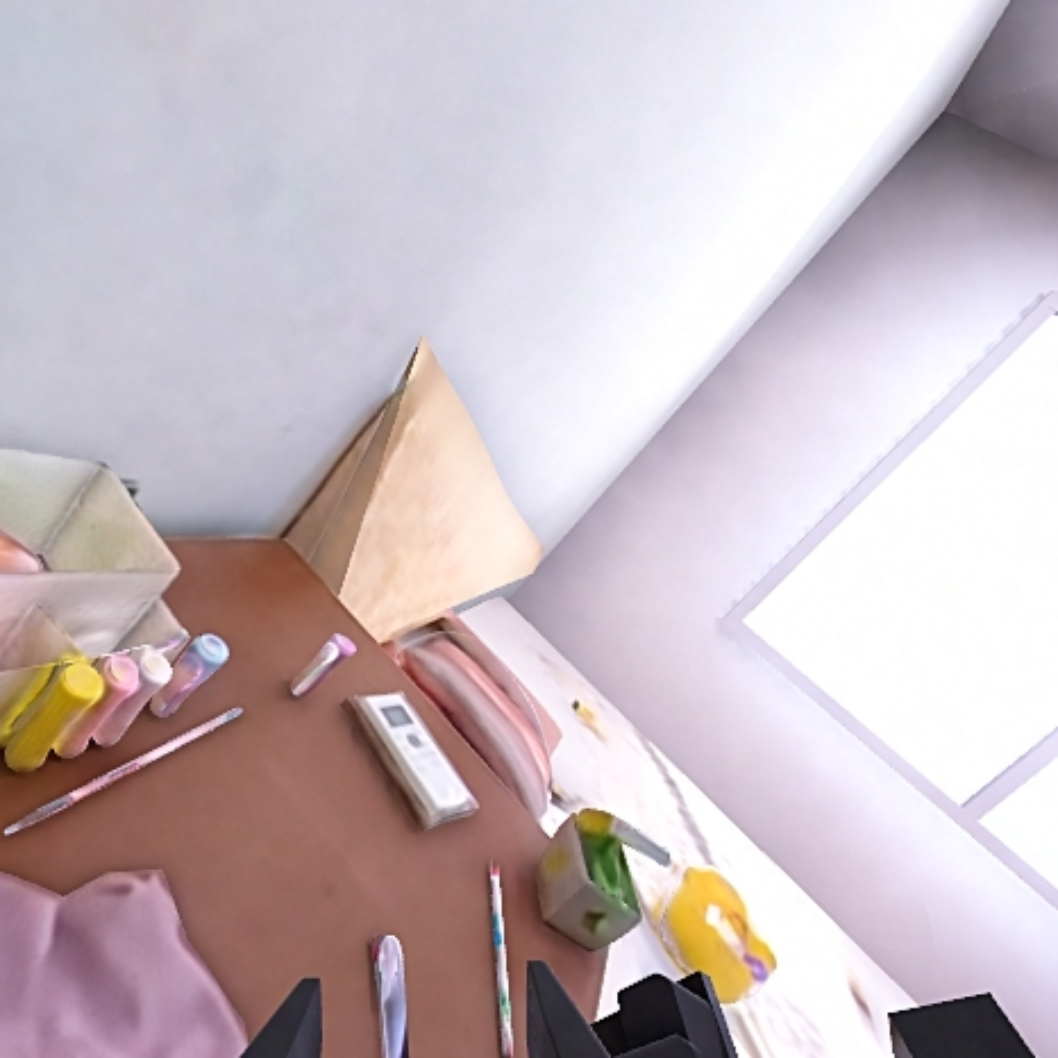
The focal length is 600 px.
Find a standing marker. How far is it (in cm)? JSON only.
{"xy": [200, 650], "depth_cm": 39.0}
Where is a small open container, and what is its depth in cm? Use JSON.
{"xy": [575, 877], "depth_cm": 50.2}
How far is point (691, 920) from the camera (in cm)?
111.5
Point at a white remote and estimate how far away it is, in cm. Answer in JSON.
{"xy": [443, 795], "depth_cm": 52.2}
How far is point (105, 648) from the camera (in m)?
0.409
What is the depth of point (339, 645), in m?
0.502
